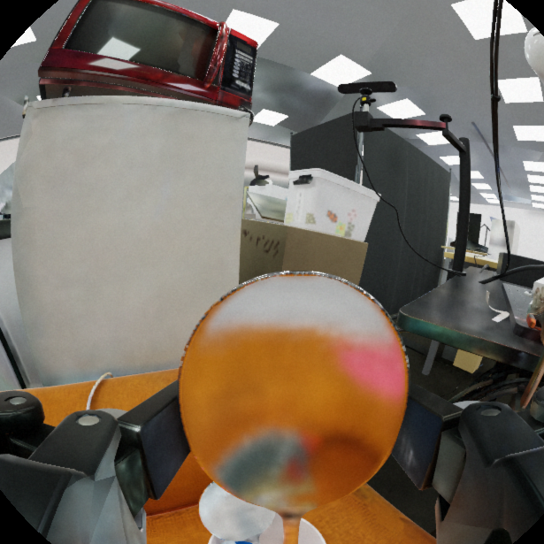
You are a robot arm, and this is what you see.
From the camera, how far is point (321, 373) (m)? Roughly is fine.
0.06 meters.

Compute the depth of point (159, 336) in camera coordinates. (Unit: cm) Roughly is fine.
43 centimeters.

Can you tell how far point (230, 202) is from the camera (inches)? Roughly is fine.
18 inches.

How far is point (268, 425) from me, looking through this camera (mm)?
64 millimeters.

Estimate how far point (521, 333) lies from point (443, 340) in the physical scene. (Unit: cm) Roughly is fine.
10 centimeters.

